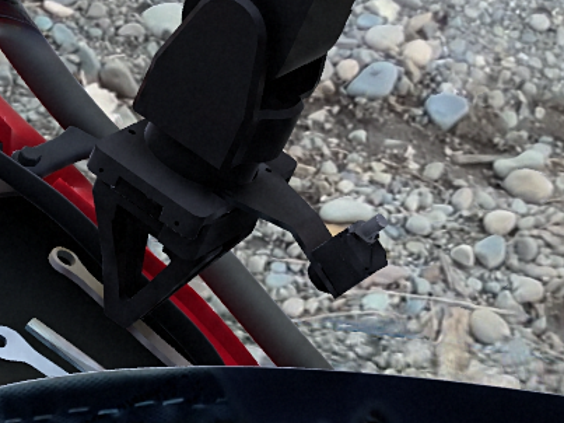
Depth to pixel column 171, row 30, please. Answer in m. Depth: 2.40 m.
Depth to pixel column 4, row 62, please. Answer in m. Depth: 2.36 m.
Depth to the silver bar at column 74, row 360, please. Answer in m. Depth: 1.44 m.
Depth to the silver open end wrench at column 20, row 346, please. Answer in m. Depth: 1.43 m.
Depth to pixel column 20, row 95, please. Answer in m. Depth: 2.35 m.
